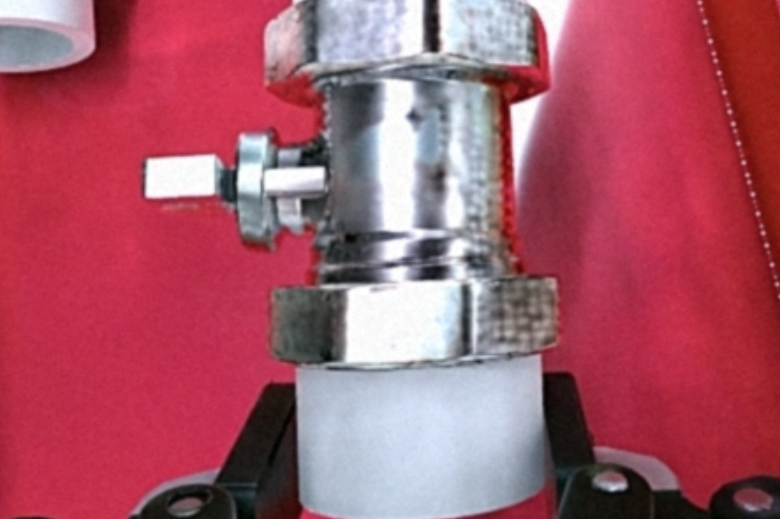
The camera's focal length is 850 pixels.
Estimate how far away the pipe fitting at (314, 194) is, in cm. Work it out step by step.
Real size ≈ 5.7 cm
Edges: (146, 203), (513, 185)
Size in the image = √((513 - 146)² + (203 - 185)²) = 367 px
Distance from the camera = focal length · real size / size in the image = 850 · 5.7 / 367 = 13.2 cm
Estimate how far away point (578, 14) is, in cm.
23.6
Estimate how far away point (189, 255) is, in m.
0.233
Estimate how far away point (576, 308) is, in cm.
22.0
